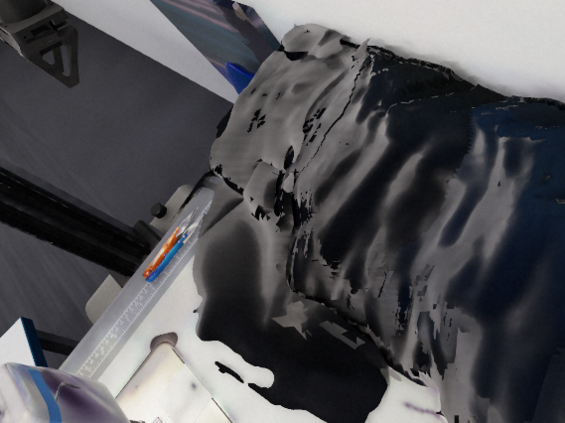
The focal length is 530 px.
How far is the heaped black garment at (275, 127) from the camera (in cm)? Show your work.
True span ≈ 33.2 cm
Endpoints: (210, 229), (338, 31)
Span in pixels = √((338 − 210)² + (229 − 31)²) = 236 px
Distance = focal length × true span / span in pixels = 530 × 33.2 / 236 = 74.6 cm
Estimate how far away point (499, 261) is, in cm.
44.2
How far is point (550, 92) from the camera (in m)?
0.56
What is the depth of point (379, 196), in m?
0.56
